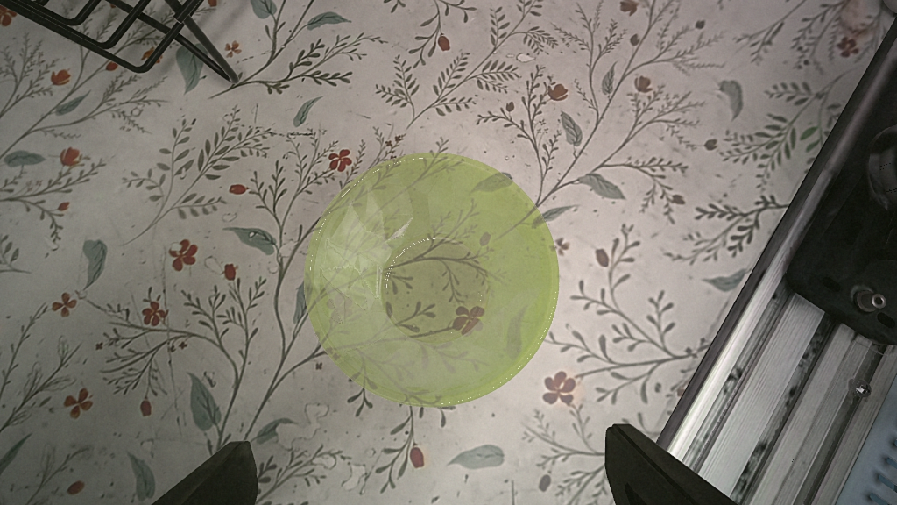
Prompt: How far are the fingers' ends from the black dish rack @ column 50, row 23 in inches? Format: JSON
Response: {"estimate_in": 9.2}

Prompt: How far is it, along the gripper's heading, from the fingertips to the short green clear cup @ column 447, row 309 in inches? Format: JSON
Response: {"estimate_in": 4.1}

Prompt: How far forward until the jaws are level with pixel column 88, row 214 in inches? Format: JSON
Response: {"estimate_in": 5.8}

Prompt: Using the camera on my hand, how far up or down is pixel column 402, row 99 from where I point in inches? Format: JSON Positive means down.
Response: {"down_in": -3.2}

Prompt: What's the approach distance from the fingertips to pixel column 278, row 111 in inches? Format: JSON
Response: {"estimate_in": 7.1}

Prompt: Robot, how far up or down in your own frame do you need to shift to line up with pixel column 278, row 111 in inches? Format: JSON Count down as positive.
Response: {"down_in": -3.0}

Prompt: sideways and vertical correction to aim the gripper at pixel column 88, row 214 in inches? Format: JSON Count right and down as positive.
Response: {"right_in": -7.9, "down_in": -0.8}

Prompt: How far should you strafe to line up with the short green clear cup @ column 447, row 309 in inches? Format: JSON Use signs: + is right.
Response: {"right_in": 0.3}

